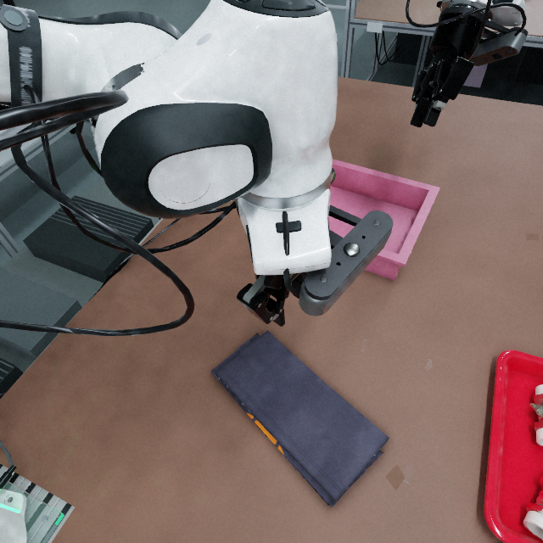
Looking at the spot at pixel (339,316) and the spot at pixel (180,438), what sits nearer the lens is the spot at pixel (180,438).
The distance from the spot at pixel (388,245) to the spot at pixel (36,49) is 86cm.
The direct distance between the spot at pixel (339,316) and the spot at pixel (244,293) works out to 49cm.
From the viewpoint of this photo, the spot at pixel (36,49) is 28cm away.
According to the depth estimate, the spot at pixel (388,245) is 100cm from the camera.
